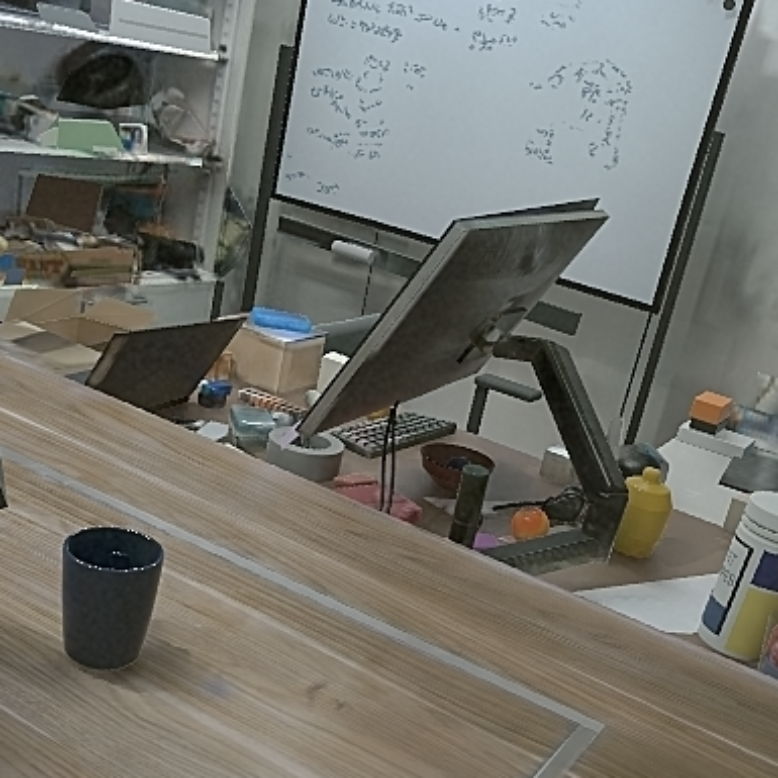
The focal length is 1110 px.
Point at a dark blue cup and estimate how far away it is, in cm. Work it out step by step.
Position in the image: (124, 566)
Edge pixels: (107, 670), (114, 527)
Size in the image = √((114 - 107)² + (670 - 527)²) = 143 px
Real size ≈ 12.5 cm
Depth = focal length × real size / size in the image = 1110 × 12.5 / 143 = 97.0 cm
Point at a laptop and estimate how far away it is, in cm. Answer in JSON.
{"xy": [158, 364], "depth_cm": 181.1}
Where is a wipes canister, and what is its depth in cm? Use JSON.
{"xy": [730, 627], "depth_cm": 147.2}
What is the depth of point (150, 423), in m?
1.546
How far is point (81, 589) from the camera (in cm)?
92.0
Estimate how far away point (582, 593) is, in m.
1.580
